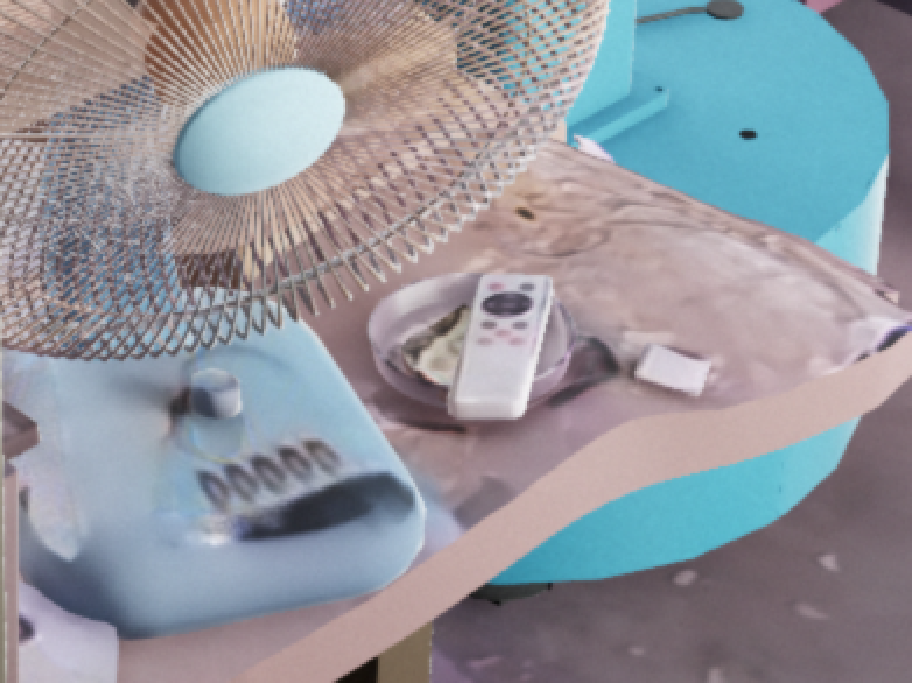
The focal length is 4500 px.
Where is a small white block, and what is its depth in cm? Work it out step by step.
Location: (658, 369)
Edge pixels: (639, 360), (706, 377)
Span in pixels = √((706 - 639)² + (377 - 360)²) = 69 px
Actual span ≈ 4.0 cm
Depth = focal length · actual span / span in pixels = 4500 · 4.0 / 69 = 260.9 cm
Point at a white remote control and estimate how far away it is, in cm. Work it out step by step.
Location: (483, 367)
Edge pixels: (464, 337), (538, 356)
Span in pixels = √((538 - 464)² + (356 - 337)²) = 76 px
Actual span ≈ 4.6 cm
Depth = focal length · actual span / span in pixels = 4500 · 4.6 / 76 = 272.4 cm
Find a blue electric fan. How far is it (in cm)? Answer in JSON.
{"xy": [178, 474], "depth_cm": 245.2}
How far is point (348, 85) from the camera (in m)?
2.277
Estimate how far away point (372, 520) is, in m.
2.436
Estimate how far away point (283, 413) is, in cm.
250.3
